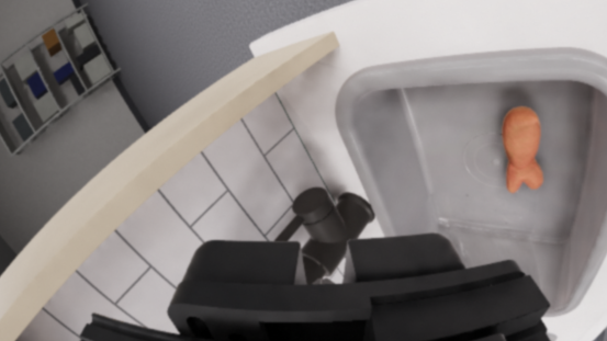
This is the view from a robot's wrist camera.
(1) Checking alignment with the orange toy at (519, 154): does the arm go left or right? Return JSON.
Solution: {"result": "right"}
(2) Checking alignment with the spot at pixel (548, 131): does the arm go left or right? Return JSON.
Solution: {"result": "right"}
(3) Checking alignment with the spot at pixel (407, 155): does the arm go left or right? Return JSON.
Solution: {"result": "right"}
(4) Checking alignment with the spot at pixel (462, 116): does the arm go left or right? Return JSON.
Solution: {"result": "right"}
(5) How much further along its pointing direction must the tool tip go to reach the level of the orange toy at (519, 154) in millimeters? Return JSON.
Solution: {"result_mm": 37}
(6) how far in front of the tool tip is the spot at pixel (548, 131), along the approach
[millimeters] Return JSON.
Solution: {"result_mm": 42}
